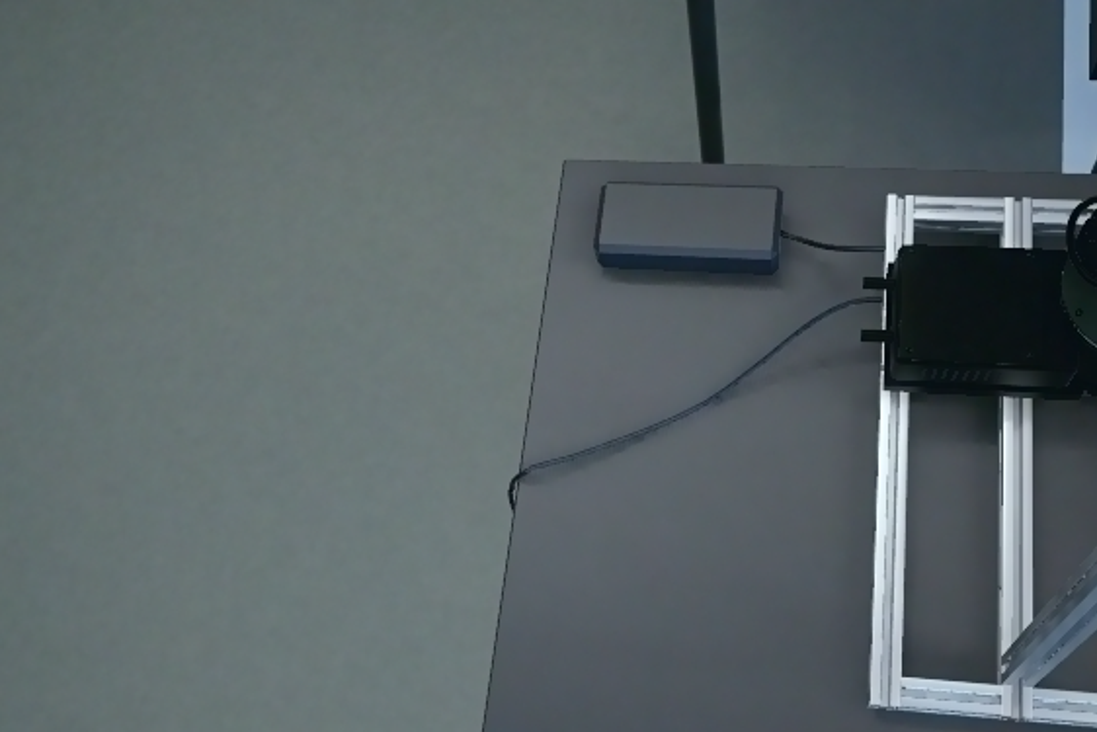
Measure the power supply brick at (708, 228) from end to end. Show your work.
Actual span ≈ 13.9 cm
Edge pixels: (595, 225), (780, 230)
Span in the image = sqrt((780 - 595)^2 + (230 - 225)^2) = 185 px
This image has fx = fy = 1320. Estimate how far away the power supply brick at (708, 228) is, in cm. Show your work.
Depth = focal length * actual span / span in the image = 1320 * 13.9 / 185 = 99.2 cm
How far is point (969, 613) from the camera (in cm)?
90.3
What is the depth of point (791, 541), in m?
0.939
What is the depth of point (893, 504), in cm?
91.8
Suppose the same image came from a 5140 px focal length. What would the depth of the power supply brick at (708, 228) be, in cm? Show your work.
Depth = focal length * actual span / span in the image = 5140 * 13.9 / 185 = 386.2 cm
